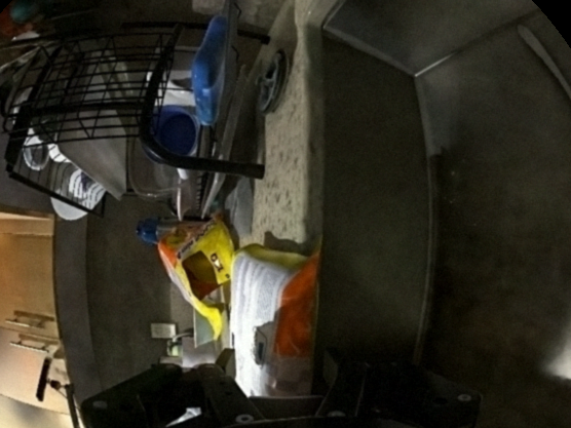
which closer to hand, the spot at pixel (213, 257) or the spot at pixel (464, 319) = spot at pixel (464, 319)
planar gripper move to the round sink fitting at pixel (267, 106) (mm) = left 10, up 233
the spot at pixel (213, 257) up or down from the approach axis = up
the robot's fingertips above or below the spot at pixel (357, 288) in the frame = below
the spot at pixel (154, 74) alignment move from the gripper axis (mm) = left 148, up 292
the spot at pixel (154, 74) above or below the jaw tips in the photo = above
